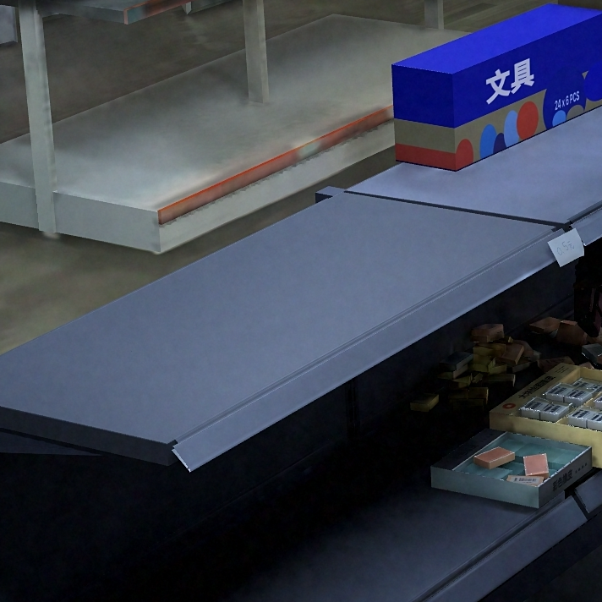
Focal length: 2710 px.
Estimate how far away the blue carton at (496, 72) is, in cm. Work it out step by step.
True size ≈ 15.1 cm
Edges: (480, 30), (523, 141)
Apparent size = √((523 − 480)² + (141 − 30)²) = 119 px
Distance = focal length × true size / apparent size = 2710 × 15.1 / 119 = 343.9 cm
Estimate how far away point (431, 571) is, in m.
2.923
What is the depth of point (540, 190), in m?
3.143
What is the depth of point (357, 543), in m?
2.997
